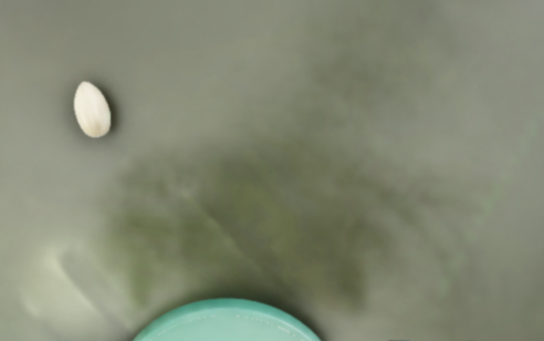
3D distance between the spot at (269, 24) and the spot at (257, 332) ... 103 mm.
the spot at (525, 142)–the spot at (85, 244) distance ... 154 mm.
depth reading for the spot at (257, 332) ... 152 mm.
